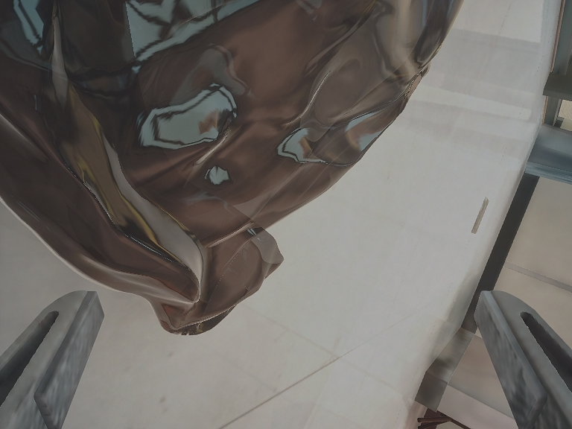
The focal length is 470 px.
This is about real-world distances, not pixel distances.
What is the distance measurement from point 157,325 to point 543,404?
0.209 meters

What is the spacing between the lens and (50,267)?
18.4 cm

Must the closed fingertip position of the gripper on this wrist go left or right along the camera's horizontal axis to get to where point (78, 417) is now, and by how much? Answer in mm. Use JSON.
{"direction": "left", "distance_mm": 102}

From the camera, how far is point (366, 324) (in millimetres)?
690

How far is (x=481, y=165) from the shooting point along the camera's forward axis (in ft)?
3.733

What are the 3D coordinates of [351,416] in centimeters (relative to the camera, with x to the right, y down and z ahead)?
(12.0, 37.0, 85.3)

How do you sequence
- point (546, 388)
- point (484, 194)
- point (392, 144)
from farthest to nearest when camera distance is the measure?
point (484, 194)
point (392, 144)
point (546, 388)

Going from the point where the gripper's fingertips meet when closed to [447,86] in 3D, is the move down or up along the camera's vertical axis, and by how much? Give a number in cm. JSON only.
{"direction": "up", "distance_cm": 18.8}

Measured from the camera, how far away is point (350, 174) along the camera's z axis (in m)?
0.422

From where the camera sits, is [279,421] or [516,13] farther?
[516,13]

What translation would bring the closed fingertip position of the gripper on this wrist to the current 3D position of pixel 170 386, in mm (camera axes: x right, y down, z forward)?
(-73, 86, 177)

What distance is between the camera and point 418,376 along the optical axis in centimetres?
168.8

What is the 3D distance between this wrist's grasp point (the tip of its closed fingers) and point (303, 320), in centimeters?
34.9

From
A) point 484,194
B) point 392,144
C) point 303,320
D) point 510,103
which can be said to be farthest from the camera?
point 484,194

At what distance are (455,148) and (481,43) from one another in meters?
0.176

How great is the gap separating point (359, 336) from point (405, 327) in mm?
383

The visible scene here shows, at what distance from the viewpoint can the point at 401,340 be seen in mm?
1043

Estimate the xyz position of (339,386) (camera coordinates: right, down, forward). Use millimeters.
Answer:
(78, 250, 680)

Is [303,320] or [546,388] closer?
[546,388]

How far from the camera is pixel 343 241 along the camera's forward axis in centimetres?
47.1

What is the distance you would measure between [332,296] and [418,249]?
1.235ft

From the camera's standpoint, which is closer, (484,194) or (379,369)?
(379,369)

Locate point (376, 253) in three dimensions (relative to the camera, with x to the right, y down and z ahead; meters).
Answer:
(0.115, 0.050, 0.595)

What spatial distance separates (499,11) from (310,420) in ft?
2.136

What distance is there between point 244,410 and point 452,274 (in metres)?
1.183

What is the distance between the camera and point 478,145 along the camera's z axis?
3.243 ft

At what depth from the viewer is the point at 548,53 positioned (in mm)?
1587
